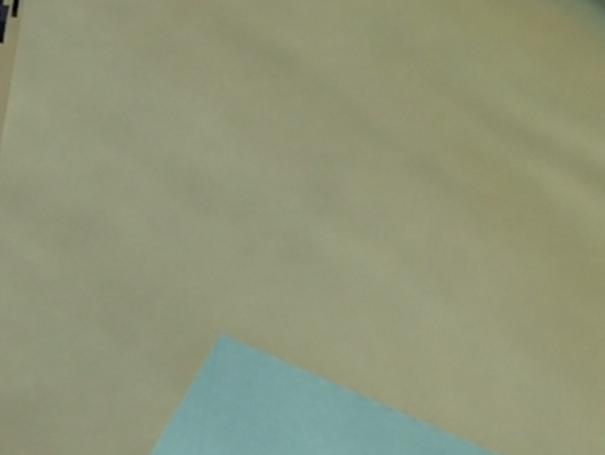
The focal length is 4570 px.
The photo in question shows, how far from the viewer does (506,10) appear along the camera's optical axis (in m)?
0.842

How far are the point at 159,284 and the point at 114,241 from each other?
1.2 cm

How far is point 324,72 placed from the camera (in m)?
0.828

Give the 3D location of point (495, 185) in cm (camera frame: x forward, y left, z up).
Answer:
(81.6, -3.4, 0.8)

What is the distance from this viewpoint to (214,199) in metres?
0.806

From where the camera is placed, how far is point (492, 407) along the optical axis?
30.96 inches

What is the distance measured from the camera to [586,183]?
819 mm

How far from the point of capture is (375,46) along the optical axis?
83.3 cm

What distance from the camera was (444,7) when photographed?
33.10 inches

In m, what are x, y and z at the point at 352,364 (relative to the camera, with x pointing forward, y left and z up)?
(0.788, -0.009, -0.024)

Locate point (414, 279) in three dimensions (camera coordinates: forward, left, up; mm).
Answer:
(801, -20, -9)

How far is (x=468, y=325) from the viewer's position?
79.7 centimetres

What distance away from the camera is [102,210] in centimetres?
80.2
